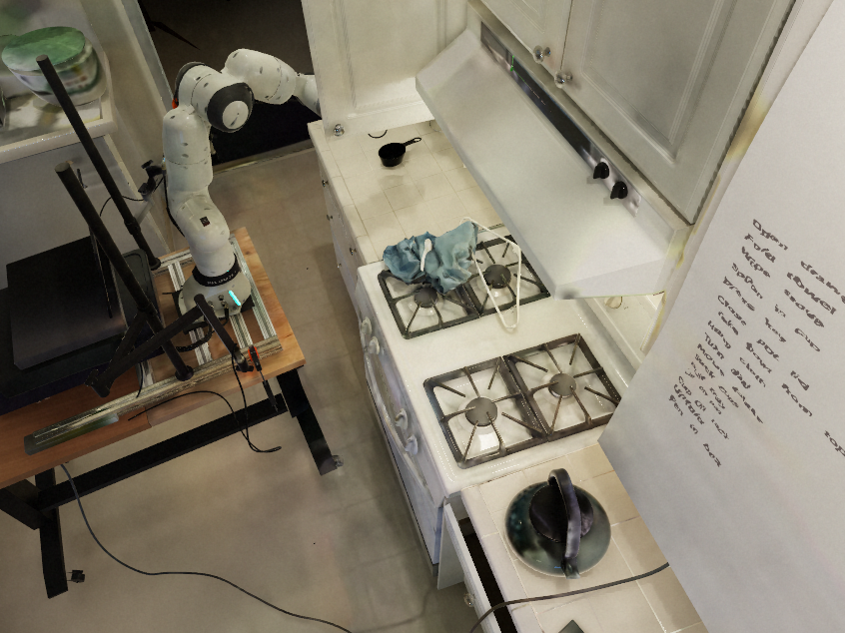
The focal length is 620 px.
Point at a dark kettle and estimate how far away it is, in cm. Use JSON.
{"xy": [569, 567], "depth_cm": 120.9}
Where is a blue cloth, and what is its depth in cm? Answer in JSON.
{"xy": [448, 277], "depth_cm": 174.8}
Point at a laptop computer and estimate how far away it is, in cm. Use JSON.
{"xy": [73, 277], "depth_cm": 171.9}
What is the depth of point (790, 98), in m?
0.640
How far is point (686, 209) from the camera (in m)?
0.869
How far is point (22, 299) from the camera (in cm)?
168.6
